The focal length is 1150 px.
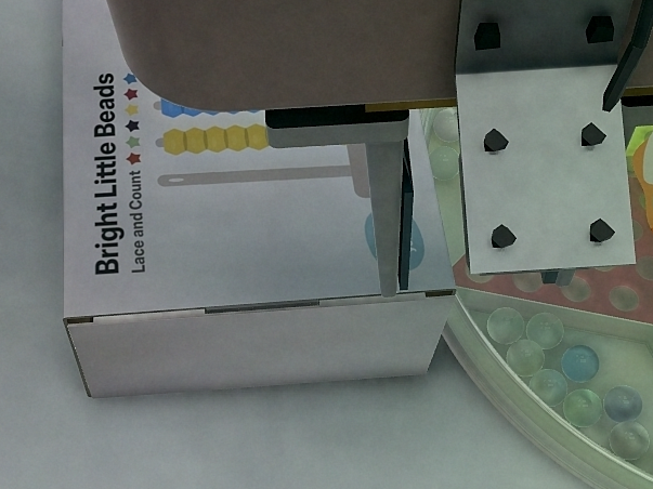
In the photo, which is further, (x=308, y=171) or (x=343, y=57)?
(x=308, y=171)

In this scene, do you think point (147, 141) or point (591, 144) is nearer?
point (591, 144)

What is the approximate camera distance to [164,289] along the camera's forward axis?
360 mm

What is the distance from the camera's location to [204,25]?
0.608 ft

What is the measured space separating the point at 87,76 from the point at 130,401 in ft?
0.379

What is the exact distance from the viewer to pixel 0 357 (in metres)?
0.411

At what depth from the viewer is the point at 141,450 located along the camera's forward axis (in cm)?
39.5

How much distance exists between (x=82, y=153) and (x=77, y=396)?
0.284 ft

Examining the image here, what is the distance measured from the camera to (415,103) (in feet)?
0.699

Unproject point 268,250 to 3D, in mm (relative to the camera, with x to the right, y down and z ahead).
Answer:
(-19, 2, 370)

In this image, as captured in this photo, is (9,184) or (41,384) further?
(9,184)

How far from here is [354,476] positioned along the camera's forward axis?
394 mm

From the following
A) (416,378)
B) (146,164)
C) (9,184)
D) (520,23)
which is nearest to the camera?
(520,23)

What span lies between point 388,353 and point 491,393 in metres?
0.042

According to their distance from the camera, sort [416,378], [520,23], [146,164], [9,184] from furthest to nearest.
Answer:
[9,184]
[416,378]
[146,164]
[520,23]

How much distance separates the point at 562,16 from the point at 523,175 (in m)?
0.026

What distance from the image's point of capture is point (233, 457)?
1.297ft

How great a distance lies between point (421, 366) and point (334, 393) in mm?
33

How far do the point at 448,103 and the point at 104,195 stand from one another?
19.0 cm

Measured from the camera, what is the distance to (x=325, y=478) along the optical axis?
0.393 metres

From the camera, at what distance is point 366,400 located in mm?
410

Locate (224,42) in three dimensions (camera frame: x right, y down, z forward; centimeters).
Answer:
(-1.7, -3.3, 18.9)

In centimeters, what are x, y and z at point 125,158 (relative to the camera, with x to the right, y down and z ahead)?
(-6.8, -2.9, 38.7)
